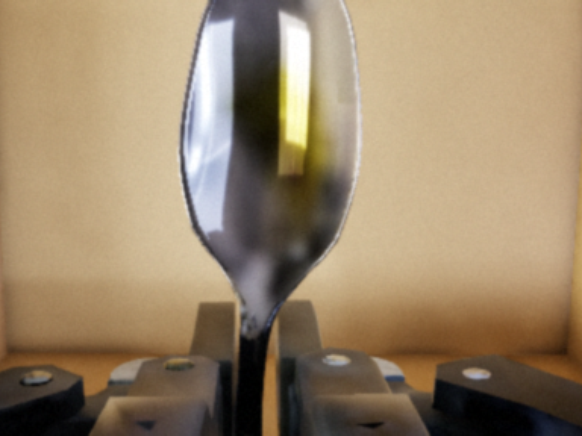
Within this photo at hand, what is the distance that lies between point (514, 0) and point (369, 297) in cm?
19.7

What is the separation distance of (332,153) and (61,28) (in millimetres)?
390

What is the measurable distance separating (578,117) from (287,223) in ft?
1.342

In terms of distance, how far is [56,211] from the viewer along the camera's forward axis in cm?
50.4

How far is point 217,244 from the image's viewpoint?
0.141 metres

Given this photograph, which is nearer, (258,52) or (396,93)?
(258,52)

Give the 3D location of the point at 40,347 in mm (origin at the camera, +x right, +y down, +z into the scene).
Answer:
(-158, 82, 517)

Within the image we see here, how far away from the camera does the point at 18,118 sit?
494 mm

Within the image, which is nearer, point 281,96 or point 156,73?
point 281,96

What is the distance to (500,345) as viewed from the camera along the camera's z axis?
20.84 inches

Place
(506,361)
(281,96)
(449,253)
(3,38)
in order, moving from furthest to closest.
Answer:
(449,253) > (3,38) > (281,96) > (506,361)

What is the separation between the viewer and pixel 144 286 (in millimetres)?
514

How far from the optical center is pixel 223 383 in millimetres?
125

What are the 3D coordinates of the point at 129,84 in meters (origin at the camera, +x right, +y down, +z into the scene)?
(-0.096, -0.080, 0.493)

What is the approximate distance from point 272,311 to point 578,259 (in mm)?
415

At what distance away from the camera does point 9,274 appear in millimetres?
509

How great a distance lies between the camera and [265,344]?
0.139 meters

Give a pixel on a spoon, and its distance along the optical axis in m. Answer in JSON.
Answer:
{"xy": [294, 129], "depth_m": 0.140}
